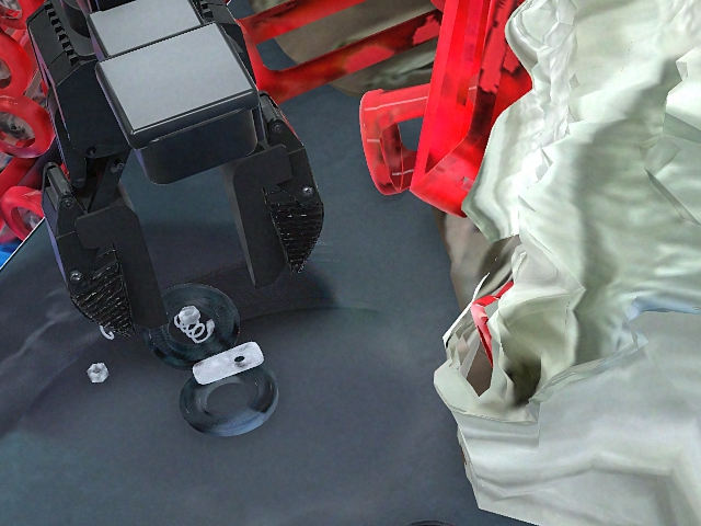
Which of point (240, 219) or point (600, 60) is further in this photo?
point (240, 219)

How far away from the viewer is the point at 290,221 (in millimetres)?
819

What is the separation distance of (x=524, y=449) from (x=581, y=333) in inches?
3.41

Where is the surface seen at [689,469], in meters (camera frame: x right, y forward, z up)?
(0.133, 0.706, -0.081)

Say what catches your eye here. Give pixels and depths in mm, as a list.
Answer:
- small white link plate [205, 369]: 868 mm
- dark ring [228, 315]: 893 mm

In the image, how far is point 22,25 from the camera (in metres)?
1.121

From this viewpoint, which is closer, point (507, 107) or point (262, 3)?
point (507, 107)

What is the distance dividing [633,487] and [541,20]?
213 mm

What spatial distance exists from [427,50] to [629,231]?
14.93 inches

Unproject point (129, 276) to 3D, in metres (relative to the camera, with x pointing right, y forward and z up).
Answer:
(-0.099, 0.808, -0.006)

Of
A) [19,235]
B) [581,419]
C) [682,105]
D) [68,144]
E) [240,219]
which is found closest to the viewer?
[682,105]

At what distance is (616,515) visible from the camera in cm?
75.0

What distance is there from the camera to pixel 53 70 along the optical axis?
2.366 ft

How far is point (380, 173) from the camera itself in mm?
922

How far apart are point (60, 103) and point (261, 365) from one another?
0.654ft

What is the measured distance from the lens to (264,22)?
103.1 centimetres

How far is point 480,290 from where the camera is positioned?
33.94 inches

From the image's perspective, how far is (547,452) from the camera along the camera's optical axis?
735 mm
